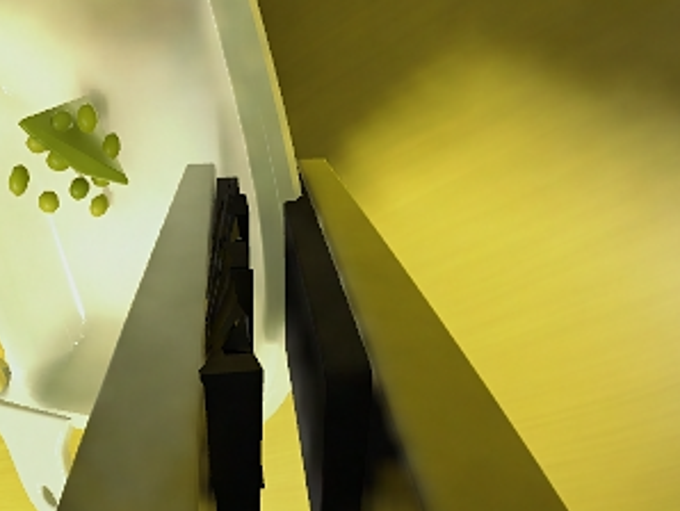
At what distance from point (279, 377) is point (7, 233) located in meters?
0.073

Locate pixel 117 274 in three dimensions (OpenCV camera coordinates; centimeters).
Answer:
(-4.2, 0.4, 11.6)

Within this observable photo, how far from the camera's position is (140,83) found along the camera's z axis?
96 mm

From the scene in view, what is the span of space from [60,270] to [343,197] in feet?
0.258

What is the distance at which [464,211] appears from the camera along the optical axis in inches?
4.62

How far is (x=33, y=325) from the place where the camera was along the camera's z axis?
120 mm

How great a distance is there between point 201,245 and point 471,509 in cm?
3.6

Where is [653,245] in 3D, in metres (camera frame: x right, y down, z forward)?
(0.055, -0.001, 0.102)

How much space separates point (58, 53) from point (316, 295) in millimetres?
79

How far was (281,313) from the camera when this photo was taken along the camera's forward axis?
0.245 feet

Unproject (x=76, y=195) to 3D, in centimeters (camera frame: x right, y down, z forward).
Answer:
(-4.4, -1.0, 10.0)

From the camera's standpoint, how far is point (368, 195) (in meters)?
0.126

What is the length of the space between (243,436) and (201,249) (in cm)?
2.0

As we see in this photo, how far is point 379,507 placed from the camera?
0.038 m

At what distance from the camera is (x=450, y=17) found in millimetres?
105

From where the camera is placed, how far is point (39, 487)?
0.125 meters

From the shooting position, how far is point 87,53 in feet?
0.321
